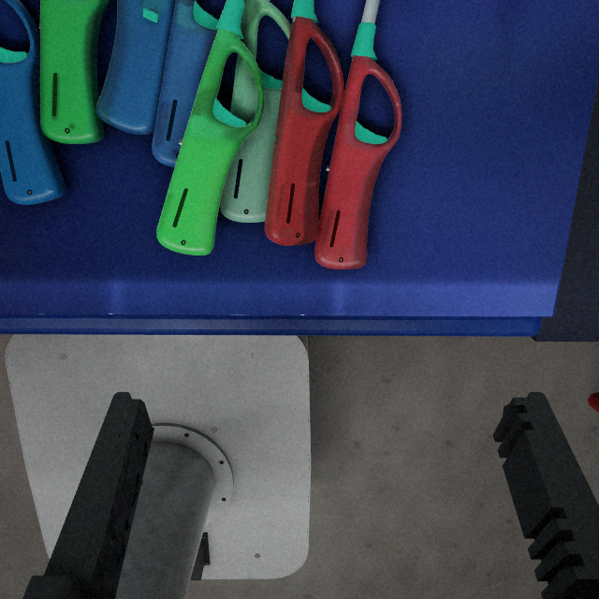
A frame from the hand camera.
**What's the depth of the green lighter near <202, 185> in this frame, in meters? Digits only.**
0.322

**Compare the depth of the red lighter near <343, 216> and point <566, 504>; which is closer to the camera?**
point <566, 504>

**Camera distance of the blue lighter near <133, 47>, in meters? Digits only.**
0.312

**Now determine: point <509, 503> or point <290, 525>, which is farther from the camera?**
point <509, 503>

